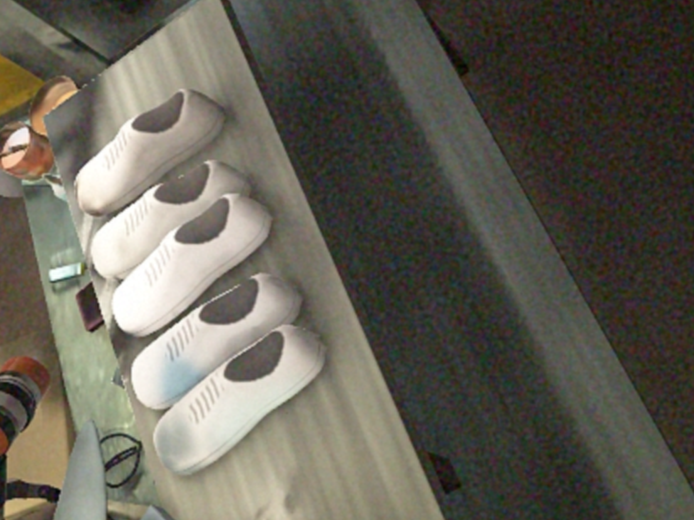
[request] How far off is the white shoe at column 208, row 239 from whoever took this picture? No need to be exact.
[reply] Somewhere near 143 centimetres.
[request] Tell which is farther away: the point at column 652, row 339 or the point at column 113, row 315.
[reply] I'd go with the point at column 652, row 339.
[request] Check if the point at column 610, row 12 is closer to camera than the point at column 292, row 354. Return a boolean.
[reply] false
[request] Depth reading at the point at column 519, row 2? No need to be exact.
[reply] About 233 centimetres.
